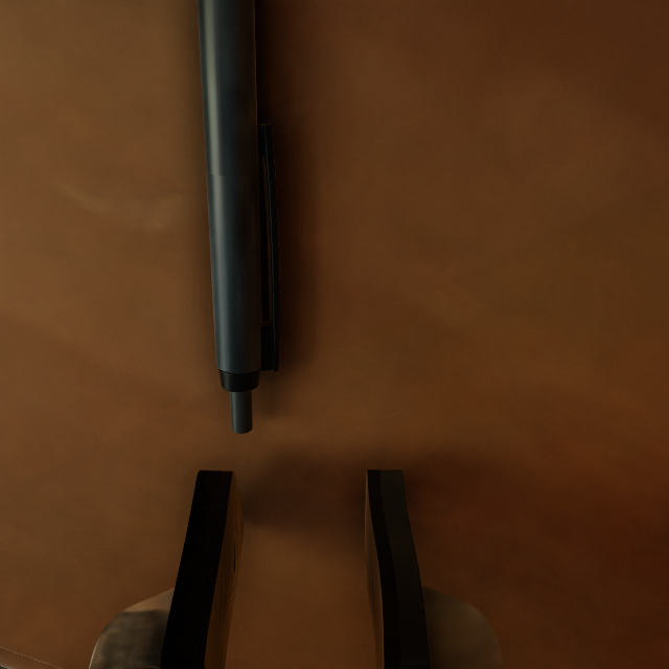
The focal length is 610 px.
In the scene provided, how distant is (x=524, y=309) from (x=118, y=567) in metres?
0.107

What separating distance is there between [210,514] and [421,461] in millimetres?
46

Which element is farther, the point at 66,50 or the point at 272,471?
the point at 272,471

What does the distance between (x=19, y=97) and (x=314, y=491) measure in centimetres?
9.5

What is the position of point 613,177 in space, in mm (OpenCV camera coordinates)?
(51, -29, 111)

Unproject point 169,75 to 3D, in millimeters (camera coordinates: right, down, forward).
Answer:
(-28, -44, 104)

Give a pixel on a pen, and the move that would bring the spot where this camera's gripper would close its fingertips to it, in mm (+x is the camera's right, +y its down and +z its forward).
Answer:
(227, 94), offset (-10, -71, -31)

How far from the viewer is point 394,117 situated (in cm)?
10.7

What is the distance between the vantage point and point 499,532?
0.138m

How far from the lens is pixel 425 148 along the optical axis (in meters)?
0.109

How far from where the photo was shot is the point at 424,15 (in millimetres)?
101

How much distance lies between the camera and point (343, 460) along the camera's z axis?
0.131 metres

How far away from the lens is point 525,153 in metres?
0.109

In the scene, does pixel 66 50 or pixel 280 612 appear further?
pixel 280 612

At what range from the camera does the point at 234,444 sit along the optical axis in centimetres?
12.9

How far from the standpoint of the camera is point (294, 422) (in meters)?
0.128

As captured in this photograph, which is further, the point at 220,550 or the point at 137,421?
the point at 137,421
